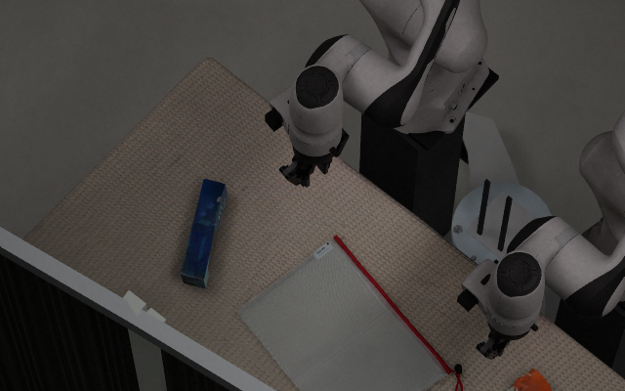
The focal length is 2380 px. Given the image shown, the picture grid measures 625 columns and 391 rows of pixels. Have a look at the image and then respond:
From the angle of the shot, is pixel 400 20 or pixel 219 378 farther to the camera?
pixel 400 20

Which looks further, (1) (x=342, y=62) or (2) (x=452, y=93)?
(2) (x=452, y=93)

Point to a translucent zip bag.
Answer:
(312, 313)

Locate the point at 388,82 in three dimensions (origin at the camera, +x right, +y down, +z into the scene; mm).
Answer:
(121, -181, 3816)

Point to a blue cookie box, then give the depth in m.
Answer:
(195, 254), 4.285 m

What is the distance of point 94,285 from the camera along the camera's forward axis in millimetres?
3186

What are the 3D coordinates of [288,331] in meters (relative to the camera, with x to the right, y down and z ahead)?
(-0.043, 0.244, 4.274)

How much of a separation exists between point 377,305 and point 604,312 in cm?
67.7

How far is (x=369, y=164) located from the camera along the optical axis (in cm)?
466.8

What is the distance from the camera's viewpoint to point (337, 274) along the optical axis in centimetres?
431.9

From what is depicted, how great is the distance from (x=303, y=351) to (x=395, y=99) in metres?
0.643

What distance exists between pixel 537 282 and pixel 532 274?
0.050 feet

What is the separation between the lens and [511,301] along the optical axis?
3665 mm

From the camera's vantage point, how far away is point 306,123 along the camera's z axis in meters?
3.814

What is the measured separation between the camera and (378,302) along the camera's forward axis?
4295 millimetres

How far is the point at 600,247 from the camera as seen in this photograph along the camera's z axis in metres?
4.208

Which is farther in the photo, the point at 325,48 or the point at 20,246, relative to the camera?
the point at 325,48

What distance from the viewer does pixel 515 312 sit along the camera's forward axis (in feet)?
12.122

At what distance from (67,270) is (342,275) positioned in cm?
118.8
